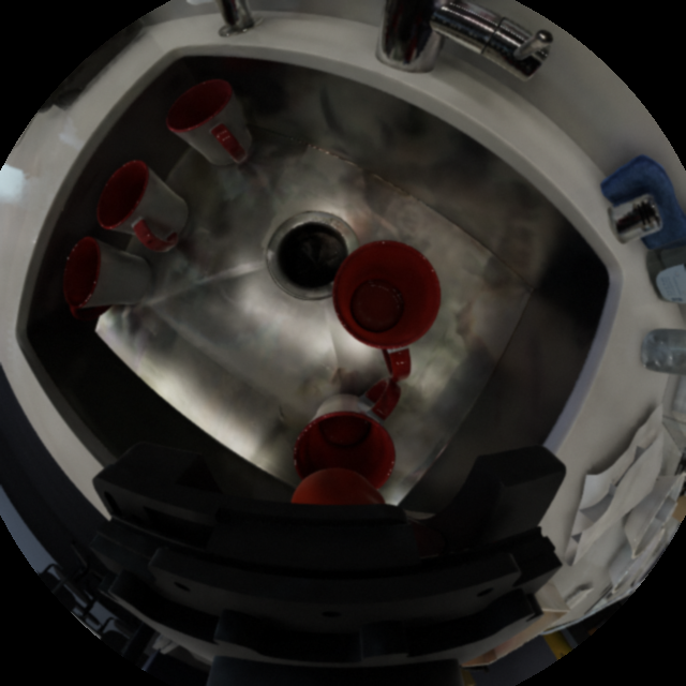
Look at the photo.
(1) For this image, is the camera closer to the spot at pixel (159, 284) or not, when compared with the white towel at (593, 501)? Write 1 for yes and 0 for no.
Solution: 0
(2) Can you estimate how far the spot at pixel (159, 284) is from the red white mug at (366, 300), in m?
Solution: 0.295 meters
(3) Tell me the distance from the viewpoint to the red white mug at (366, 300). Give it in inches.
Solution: 12.3 inches
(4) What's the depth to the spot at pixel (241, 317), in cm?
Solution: 31.9 centimeters
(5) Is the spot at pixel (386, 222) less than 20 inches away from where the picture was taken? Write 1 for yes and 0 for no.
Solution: 1
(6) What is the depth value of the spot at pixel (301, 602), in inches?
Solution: 0.7 inches
